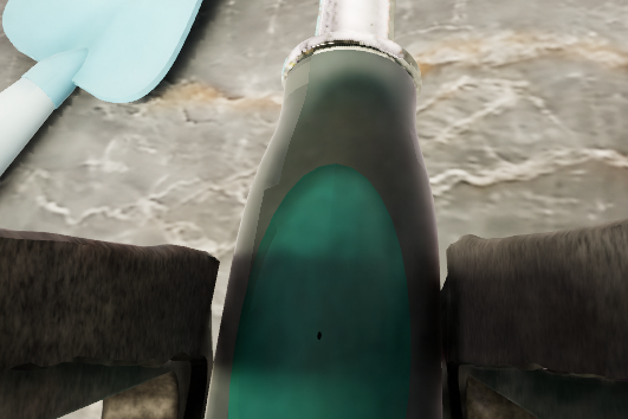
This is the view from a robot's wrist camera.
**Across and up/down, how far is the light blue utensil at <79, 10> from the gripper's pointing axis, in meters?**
left by 0.086 m, up by 0.013 m

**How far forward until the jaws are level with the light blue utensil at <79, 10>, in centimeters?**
20.6 cm

